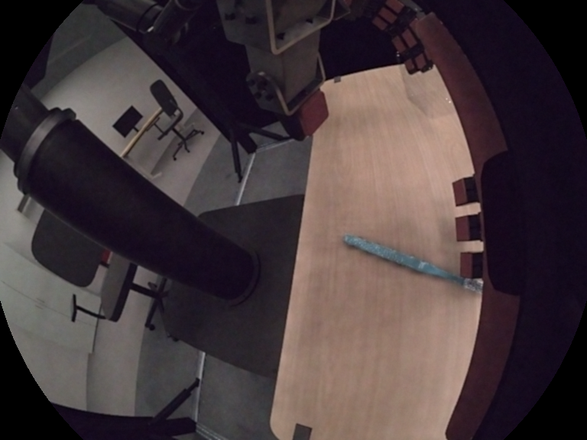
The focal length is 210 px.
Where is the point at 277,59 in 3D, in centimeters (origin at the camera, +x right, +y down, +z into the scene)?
(-0.6, -6.2, 6.5)

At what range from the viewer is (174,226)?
36.1cm

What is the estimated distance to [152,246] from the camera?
0.32 metres

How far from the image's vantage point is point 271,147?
1614 mm

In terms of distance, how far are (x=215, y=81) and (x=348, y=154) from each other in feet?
5.41

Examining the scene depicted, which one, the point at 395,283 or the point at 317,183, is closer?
the point at 395,283

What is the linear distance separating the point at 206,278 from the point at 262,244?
0.703ft

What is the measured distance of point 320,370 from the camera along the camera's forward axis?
19.2cm

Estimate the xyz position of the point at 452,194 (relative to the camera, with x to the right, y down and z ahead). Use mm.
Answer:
(210, -34, 219)

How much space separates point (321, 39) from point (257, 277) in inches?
59.86

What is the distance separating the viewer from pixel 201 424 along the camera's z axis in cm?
69.2

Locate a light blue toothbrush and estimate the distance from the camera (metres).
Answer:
(366, 246), 0.238 metres

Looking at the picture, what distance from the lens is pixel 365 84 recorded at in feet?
1.43

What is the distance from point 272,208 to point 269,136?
104.7 cm

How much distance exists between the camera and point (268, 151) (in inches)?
63.54

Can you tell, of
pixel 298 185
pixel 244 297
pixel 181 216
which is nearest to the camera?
pixel 181 216

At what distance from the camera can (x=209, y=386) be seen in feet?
2.70

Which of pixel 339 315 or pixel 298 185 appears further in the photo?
pixel 298 185
